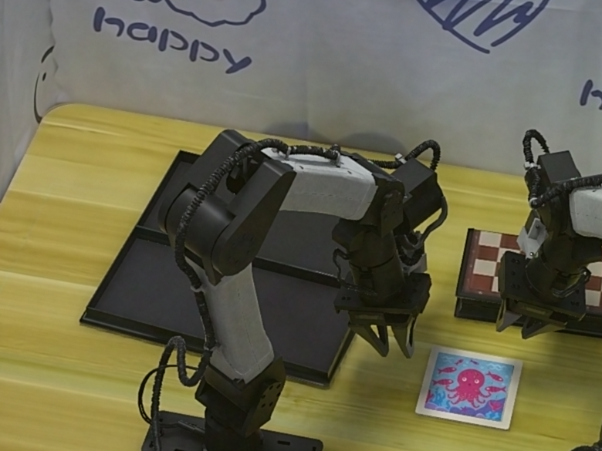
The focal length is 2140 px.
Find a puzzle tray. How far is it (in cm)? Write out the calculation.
Location: (471, 420)
Endpoints: (423, 379), (515, 396)
Size in pixels = √((515 − 423)² + (396 − 379)²) = 94 px
Actual size ≈ 11.0 cm
Depth = focal length × actual size / size in pixels = 2140 × 11.0 / 94 = 250.4 cm
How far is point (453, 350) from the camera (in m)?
2.58
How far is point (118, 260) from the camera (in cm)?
265.3
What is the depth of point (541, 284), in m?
2.43
